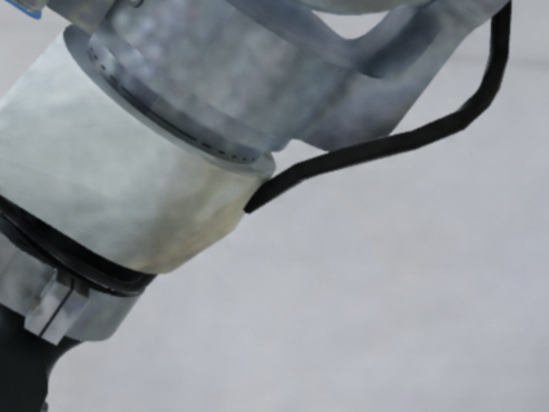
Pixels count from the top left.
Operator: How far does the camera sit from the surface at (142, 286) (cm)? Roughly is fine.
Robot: About 44 centimetres
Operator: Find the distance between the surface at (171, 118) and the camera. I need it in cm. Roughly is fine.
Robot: About 40 centimetres
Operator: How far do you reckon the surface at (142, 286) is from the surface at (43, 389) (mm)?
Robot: About 44 millimetres
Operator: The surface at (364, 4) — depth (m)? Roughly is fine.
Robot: About 0.40 metres
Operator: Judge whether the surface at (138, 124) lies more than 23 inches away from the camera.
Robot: No
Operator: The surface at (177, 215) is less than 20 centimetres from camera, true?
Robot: No
